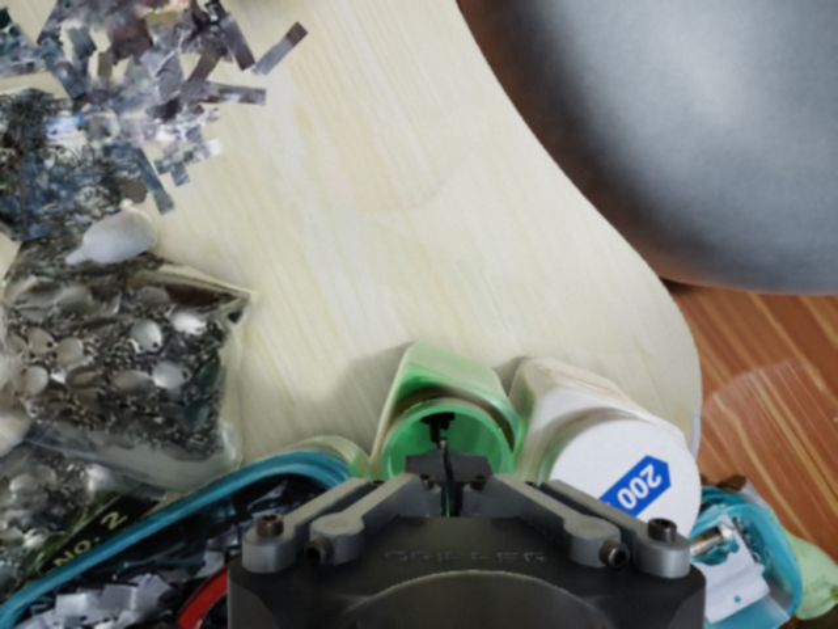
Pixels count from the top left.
Q: tool tip to the white rectangular packaging at pixel [722, 587], distance please
[A] 18.9 centimeters [B] 42.6 centimeters [C] 63.9 centimeters [D] 28.4 centimeters
A: [B]
